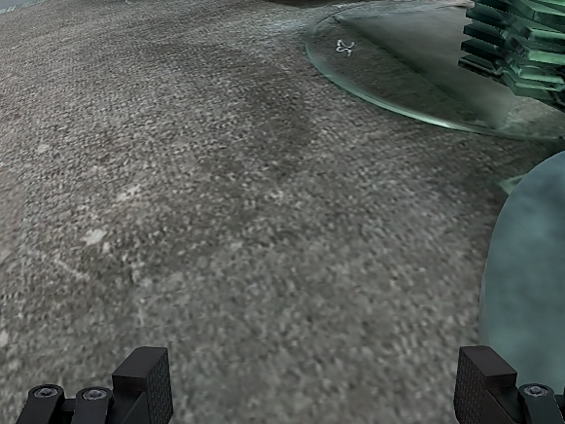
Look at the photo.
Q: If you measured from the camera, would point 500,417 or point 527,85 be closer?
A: point 500,417
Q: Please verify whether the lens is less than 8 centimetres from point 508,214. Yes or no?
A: no
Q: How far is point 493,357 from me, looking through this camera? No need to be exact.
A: 9 centimetres
